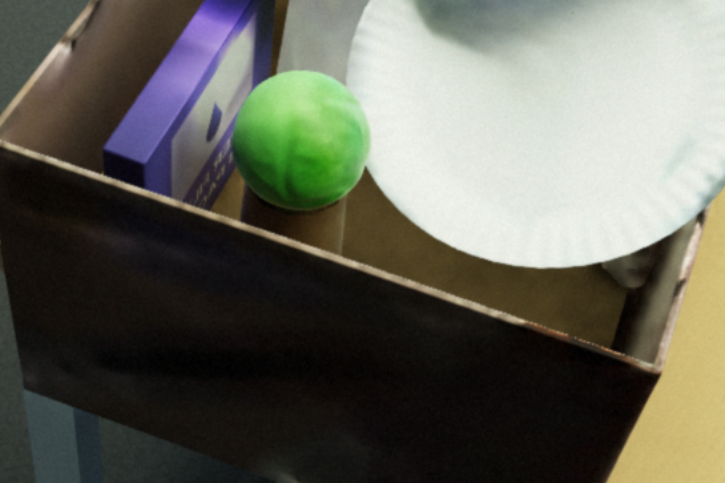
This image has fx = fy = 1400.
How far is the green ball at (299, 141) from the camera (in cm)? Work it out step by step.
Real span ≈ 7.7 cm
Endpoints: (252, 190), (350, 91)
Span in pixels = √((350 - 252)² + (190 - 91)²) = 139 px
Distance from the camera = focal length × real span / span in pixels = 1400 × 7.7 / 139 = 77.6 cm
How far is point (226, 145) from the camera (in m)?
0.92
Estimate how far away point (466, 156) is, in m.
0.80
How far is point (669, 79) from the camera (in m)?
0.78
